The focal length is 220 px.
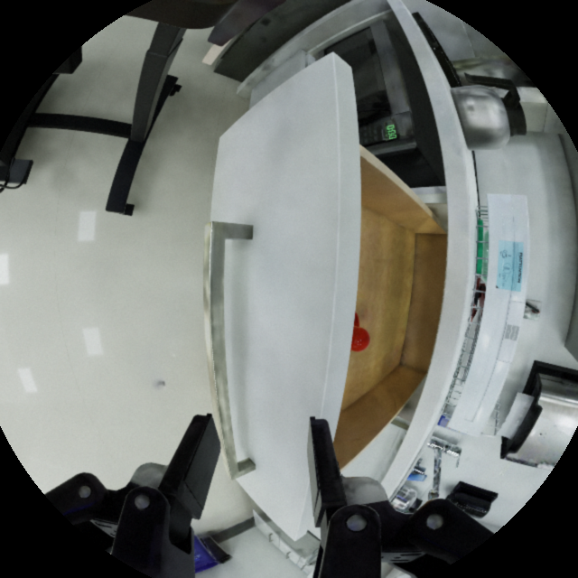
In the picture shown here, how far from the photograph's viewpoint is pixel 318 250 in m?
0.101

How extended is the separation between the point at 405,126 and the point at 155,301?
36.65 inches

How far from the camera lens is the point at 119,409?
2.086ft

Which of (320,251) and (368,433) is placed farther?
(368,433)

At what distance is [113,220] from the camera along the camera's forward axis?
57.8cm

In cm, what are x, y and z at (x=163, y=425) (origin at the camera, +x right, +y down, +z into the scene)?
(-58.1, 63.6, 77.1)

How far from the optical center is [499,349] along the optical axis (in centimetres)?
29.7

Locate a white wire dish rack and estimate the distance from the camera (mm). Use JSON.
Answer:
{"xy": [504, 241], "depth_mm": 283}

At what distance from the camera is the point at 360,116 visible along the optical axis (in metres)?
0.403

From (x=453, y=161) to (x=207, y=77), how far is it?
3.600ft

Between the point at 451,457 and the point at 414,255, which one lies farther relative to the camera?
the point at 451,457

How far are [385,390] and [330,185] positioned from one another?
47.7cm

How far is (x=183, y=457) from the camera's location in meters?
0.047

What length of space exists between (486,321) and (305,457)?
45.4 centimetres

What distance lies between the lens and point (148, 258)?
690mm

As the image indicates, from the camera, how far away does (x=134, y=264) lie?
0.657 m

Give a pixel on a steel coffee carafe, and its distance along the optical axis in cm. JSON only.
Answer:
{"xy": [477, 134], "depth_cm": 25.9}

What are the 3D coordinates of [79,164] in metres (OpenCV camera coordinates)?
(-0.744, -0.442, 0.437)

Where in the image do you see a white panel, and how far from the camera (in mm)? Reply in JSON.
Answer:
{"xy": [272, 533], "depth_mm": 916}

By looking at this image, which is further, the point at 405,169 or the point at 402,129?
the point at 405,169
